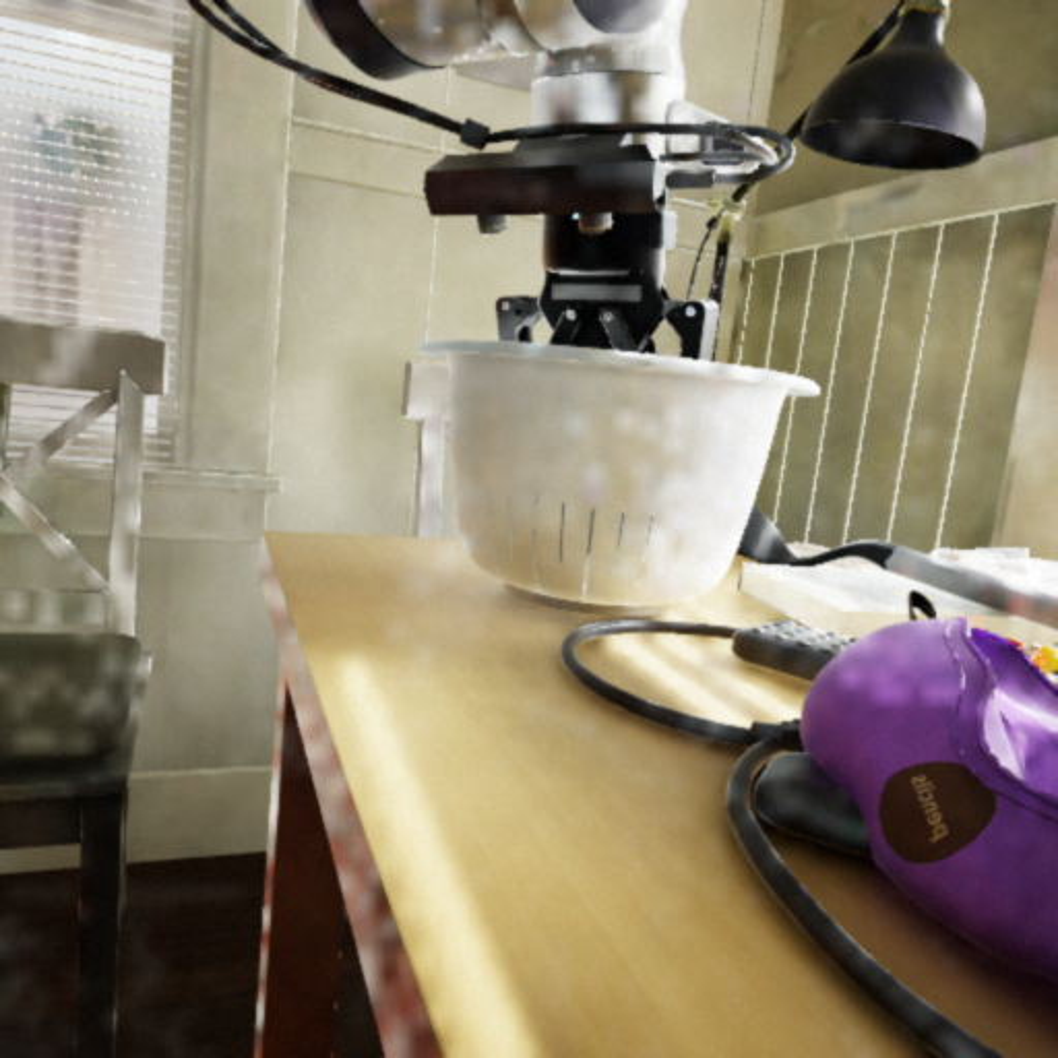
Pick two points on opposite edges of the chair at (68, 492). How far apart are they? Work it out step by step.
True size ≈ 42.5 cm
Opposite edges: (55, 624), (86, 324)
Size in the image = √((86 − 55)² + (624 − 324)²) = 302 px
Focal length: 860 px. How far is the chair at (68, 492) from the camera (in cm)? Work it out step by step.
Depth = focal length × true size / size in the image = 860 × 42.5 / 302 = 121.0 cm
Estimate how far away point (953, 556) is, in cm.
84.2
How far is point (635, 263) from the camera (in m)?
0.494
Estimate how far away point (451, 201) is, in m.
0.454
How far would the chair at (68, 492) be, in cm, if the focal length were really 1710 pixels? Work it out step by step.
Depth = focal length × true size / size in the image = 1710 × 42.5 / 302 = 240.6 cm
